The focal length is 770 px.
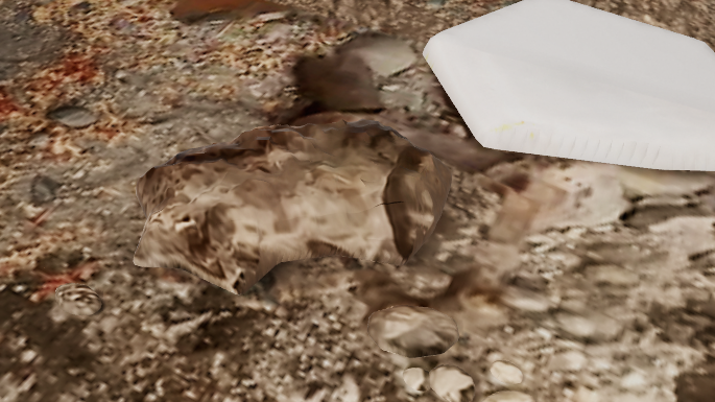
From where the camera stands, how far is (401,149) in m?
0.651

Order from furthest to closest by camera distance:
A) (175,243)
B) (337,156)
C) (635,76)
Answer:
(635,76) > (337,156) > (175,243)

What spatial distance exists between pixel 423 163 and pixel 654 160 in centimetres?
26.8

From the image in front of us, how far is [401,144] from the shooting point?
0.657 metres

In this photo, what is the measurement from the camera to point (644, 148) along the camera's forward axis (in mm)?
763

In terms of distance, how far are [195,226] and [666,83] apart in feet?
1.720

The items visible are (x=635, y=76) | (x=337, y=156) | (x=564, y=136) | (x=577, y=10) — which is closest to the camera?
(x=337, y=156)

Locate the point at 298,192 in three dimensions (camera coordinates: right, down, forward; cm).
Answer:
(-4.7, -0.7, 61.2)

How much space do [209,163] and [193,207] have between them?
0.041 m

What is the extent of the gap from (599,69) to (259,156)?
397 millimetres

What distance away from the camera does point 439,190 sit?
660 mm

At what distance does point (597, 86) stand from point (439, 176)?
24.5 centimetres

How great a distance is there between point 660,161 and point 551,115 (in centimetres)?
11.8

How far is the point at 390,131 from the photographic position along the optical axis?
26.11 inches

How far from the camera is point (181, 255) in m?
0.590

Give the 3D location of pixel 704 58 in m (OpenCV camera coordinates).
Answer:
(0.381, -0.156, 0.856)

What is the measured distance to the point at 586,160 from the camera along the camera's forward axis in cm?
77.0

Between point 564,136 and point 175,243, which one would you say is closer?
point 175,243

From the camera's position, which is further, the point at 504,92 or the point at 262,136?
the point at 504,92

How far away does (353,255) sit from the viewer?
63.4 centimetres

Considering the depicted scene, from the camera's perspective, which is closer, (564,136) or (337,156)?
(337,156)

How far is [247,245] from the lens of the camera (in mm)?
586

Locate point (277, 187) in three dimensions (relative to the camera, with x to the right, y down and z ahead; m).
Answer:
(-0.064, -0.011, 0.611)
